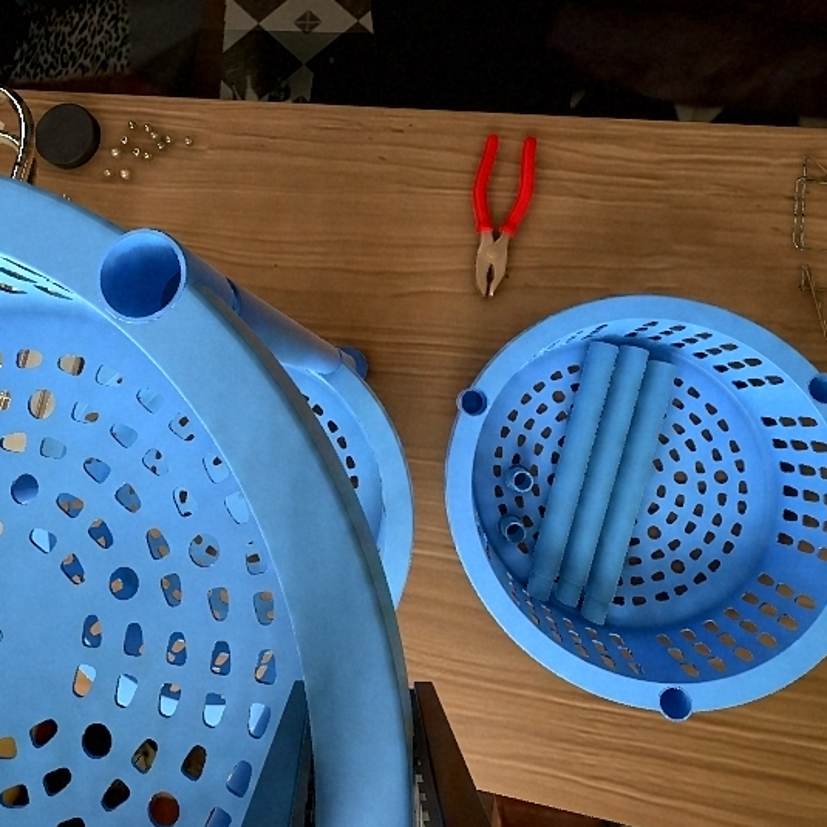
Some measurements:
Along the gripper's pointing direction, would the blue basket tier @ (473,517) lie beyond a 20 inches advance? -> No
Which way, and how far, should the hand shift sideways to be centered on the blue basket tier @ (473,517)? Roughly is fine. -> 3 inches right
